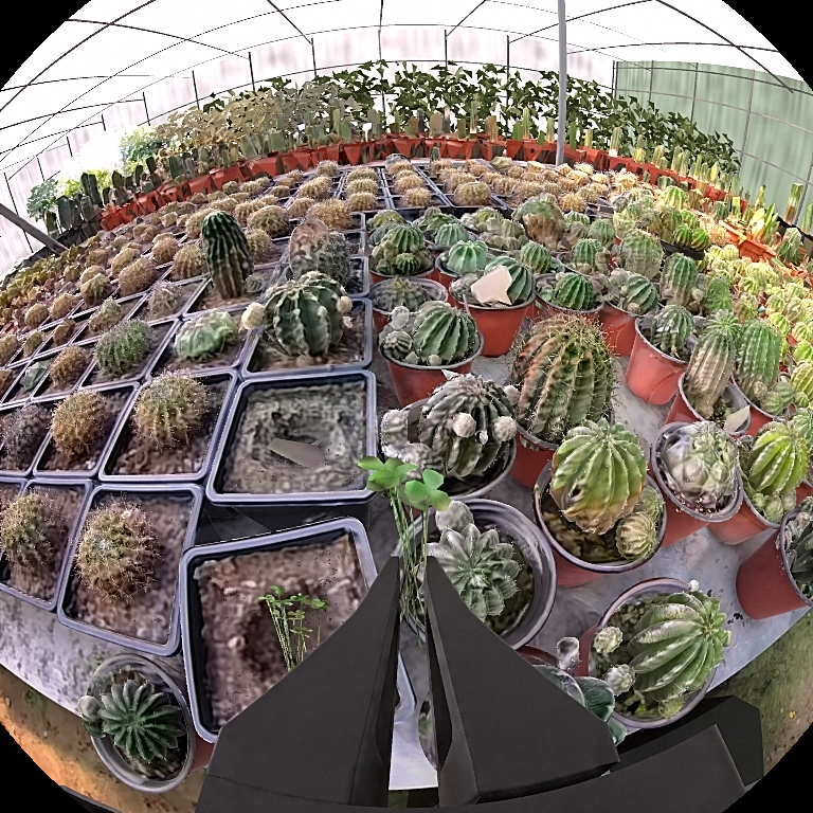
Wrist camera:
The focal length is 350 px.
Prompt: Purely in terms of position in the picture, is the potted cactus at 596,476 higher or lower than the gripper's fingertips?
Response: In the picture, the potted cactus at 596,476 appears higher than the gripper's fingertips.

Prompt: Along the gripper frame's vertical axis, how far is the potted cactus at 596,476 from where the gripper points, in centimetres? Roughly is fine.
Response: Go 3 cm down.

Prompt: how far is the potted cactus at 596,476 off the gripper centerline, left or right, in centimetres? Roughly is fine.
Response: I'd say 12 cm to the right.

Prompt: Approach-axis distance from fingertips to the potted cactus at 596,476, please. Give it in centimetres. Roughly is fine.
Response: About 10 cm along the axis.

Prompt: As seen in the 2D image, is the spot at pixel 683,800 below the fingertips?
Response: Yes.

